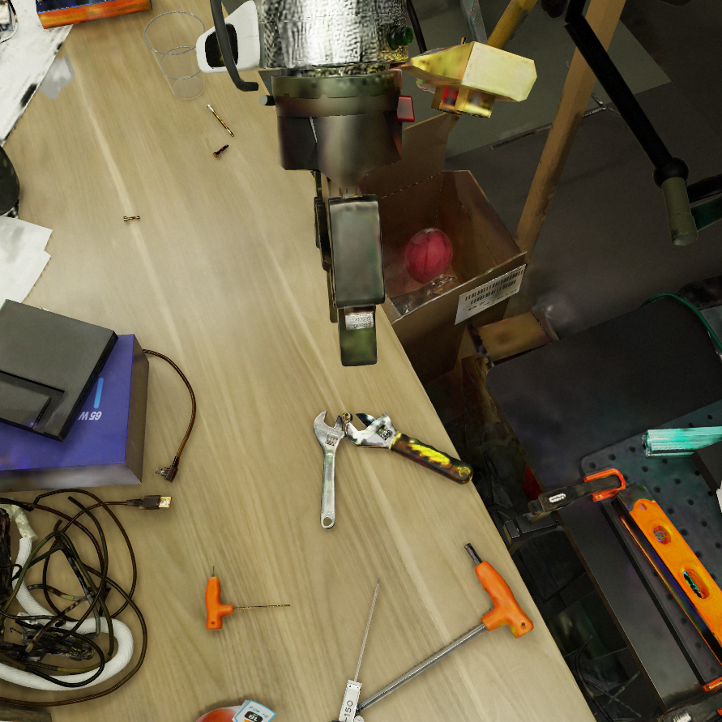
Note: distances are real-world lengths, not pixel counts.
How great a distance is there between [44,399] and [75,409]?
0.039 metres

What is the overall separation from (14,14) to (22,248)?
0.503 m

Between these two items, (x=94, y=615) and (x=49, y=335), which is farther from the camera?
(x=49, y=335)

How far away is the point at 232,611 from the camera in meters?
0.896

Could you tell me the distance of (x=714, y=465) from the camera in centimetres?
82.8

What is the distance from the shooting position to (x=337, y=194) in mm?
434

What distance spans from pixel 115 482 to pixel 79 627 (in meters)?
0.173

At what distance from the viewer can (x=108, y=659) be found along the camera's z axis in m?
0.874

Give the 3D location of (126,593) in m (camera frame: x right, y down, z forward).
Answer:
(-0.274, 0.271, 0.899)

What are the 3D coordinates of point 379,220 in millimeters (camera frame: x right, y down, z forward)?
(10, -74, 409)

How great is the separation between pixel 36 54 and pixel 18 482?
776 millimetres

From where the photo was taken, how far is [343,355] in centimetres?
45.8

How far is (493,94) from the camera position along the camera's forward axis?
418 millimetres

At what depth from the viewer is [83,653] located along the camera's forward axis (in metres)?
0.863

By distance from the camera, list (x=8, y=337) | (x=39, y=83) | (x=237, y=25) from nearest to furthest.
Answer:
(x=237, y=25) < (x=8, y=337) < (x=39, y=83)

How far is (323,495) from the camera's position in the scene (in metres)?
0.961

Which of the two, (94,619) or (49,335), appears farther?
(49,335)

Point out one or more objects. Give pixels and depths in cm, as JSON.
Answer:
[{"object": "black flat square box", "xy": [20, 367], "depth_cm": 92.9}, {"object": "blue box", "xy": [56, 480], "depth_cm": 93.6}]
